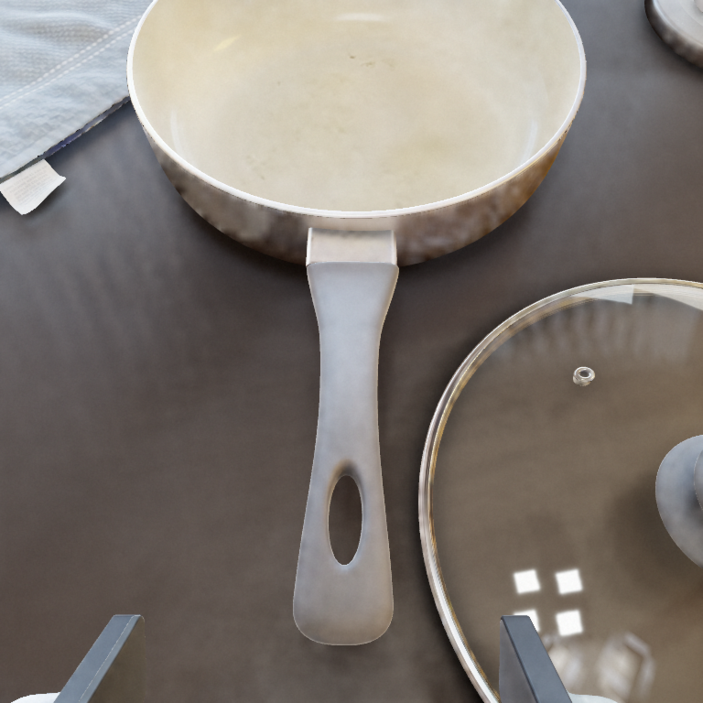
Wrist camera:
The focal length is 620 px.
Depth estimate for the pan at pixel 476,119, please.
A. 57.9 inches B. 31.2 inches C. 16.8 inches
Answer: C. 16.8 inches
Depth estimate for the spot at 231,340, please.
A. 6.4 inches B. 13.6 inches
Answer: B. 13.6 inches
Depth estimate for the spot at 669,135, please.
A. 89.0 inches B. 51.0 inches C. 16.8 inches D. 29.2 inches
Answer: C. 16.8 inches
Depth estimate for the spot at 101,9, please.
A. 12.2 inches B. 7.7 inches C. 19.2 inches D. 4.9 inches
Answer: C. 19.2 inches
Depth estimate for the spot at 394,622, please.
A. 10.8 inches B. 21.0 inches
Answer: A. 10.8 inches
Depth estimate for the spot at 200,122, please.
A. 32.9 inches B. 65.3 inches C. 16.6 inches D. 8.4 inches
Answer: C. 16.6 inches
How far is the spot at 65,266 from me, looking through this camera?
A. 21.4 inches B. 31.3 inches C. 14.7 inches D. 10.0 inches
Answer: C. 14.7 inches
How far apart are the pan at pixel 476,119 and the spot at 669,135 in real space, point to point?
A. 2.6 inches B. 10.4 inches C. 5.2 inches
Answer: C. 5.2 inches
